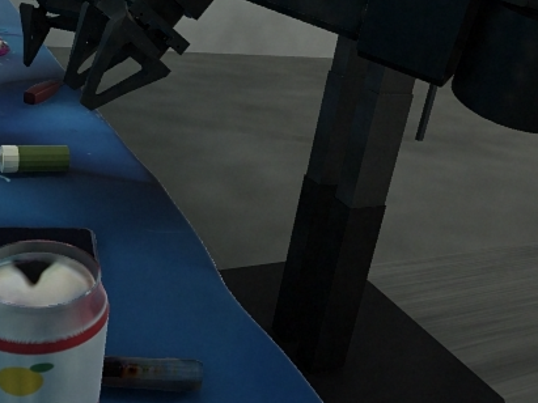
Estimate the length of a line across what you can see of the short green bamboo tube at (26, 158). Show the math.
True size ≈ 6.6 cm
Edge pixels: (0, 158), (69, 158)
Apparent size = 69 - 0 = 69 px
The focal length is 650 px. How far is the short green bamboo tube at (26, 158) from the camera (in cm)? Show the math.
Depth = focal length · true size / apparent size = 650 · 6.6 / 69 = 62.2 cm
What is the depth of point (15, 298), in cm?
27.7
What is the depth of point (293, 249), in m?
1.27
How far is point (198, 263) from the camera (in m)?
0.54
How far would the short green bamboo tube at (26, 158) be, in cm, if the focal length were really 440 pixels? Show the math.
Depth = focal length · true size / apparent size = 440 · 6.6 / 69 = 42.1 cm
